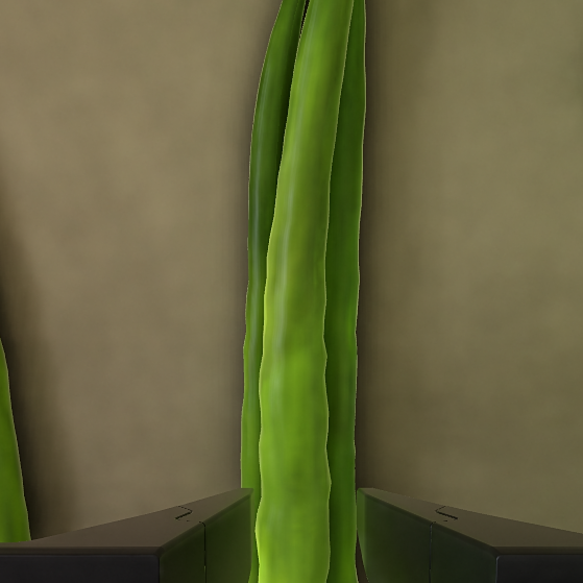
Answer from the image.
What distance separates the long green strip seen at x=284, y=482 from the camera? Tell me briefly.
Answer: 14.4 cm or so.
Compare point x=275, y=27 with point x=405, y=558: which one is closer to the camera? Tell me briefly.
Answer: The nearer one is point x=405, y=558.
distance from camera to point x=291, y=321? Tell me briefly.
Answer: Roughly 13.5 cm from the viewpoint.
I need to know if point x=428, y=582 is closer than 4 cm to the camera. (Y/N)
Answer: N
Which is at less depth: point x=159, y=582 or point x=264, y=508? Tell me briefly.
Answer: point x=159, y=582
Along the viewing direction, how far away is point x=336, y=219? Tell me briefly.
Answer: It's roughly 14.2 cm from the lens.
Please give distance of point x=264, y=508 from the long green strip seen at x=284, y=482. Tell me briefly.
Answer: approx 1.3 cm
